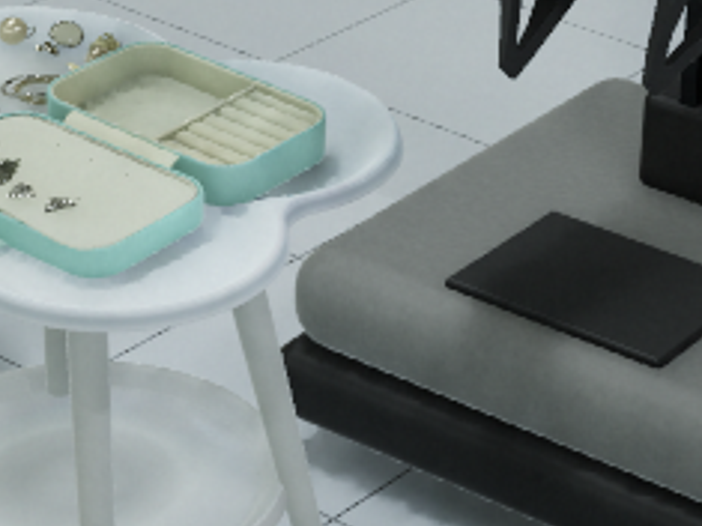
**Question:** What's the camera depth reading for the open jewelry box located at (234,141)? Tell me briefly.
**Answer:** Its depth is about 1.64 m.

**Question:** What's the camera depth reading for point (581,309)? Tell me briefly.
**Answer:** Its depth is about 2.04 m.

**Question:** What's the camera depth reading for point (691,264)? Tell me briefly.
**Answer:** Its depth is about 2.11 m.

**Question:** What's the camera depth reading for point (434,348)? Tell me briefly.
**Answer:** Its depth is about 2.07 m.

